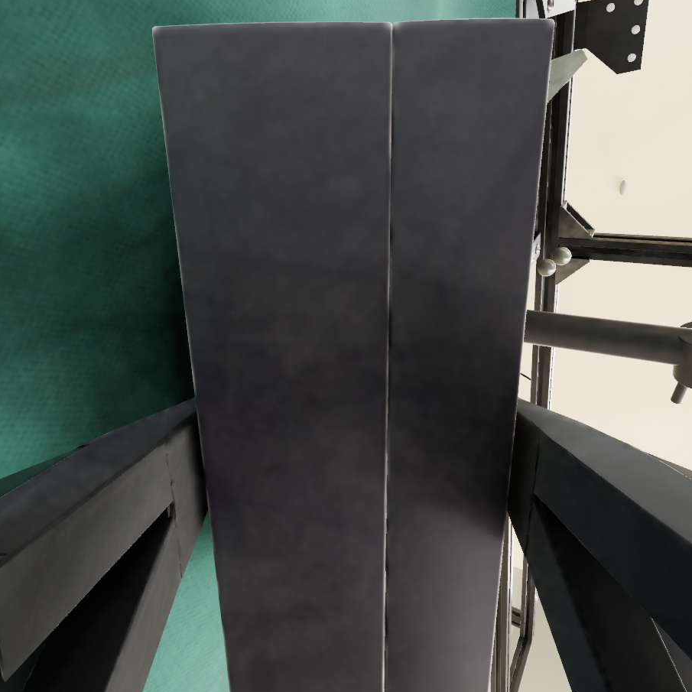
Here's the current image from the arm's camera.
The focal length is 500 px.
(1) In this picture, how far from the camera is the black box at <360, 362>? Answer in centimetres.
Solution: 7.6
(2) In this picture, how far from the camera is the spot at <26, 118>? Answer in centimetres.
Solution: 9.4
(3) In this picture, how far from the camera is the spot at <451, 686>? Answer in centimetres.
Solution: 9.8
